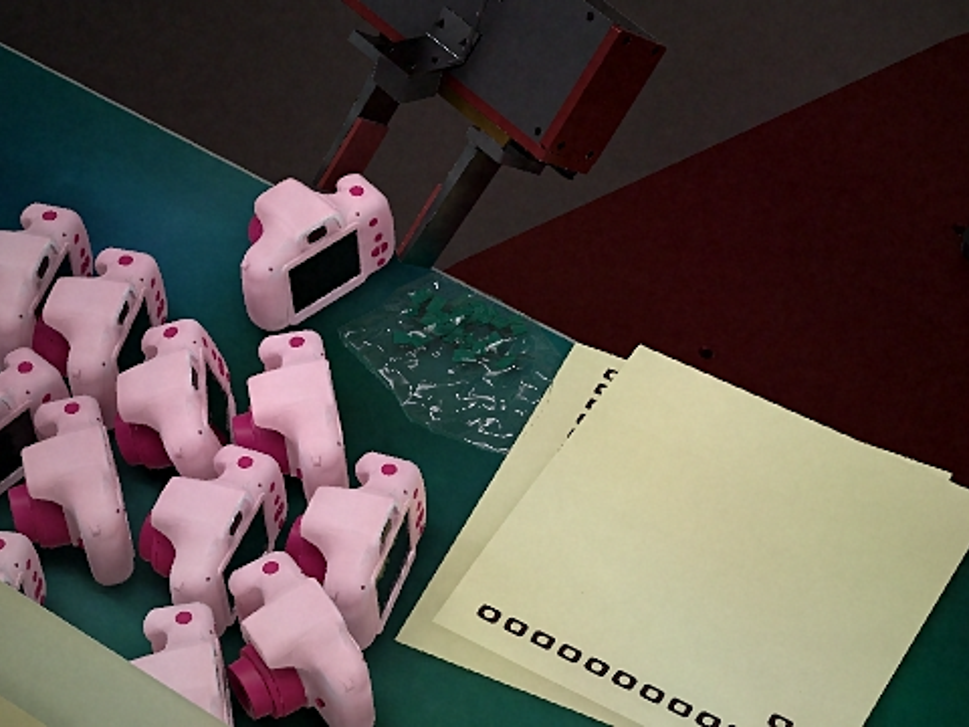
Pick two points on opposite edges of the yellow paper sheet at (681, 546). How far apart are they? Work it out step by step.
Actual size ~ 19.2 cm
Endpoints: (537, 476), (904, 654)
Size in the image = sqrt((904 - 537)**2 + (654 - 476)**2) = 408 px
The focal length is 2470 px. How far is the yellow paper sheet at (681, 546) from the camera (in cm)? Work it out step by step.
Distance = focal length * actual size / size in the image = 2470 * 19.2 / 408 = 116.2 cm
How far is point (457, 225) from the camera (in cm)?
122.5
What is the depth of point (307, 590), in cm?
105.7
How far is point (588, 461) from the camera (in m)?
1.18
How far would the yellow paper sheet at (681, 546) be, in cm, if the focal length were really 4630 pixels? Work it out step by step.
Distance = focal length * actual size / size in the image = 4630 * 19.2 / 408 = 217.9 cm
